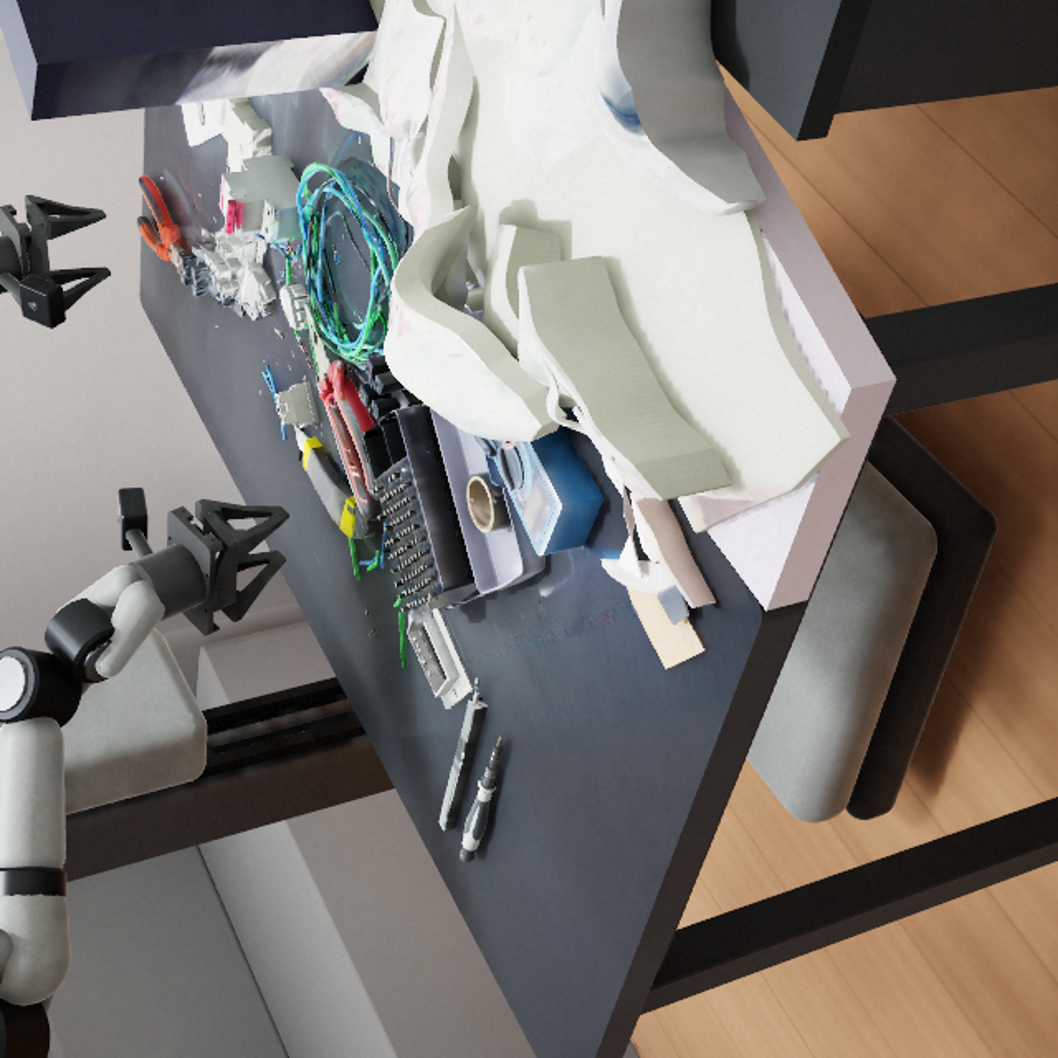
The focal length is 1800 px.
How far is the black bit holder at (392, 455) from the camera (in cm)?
142.2
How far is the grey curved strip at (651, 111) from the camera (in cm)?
99.2
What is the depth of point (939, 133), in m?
2.02
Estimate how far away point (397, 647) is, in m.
1.62
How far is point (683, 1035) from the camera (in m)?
3.04
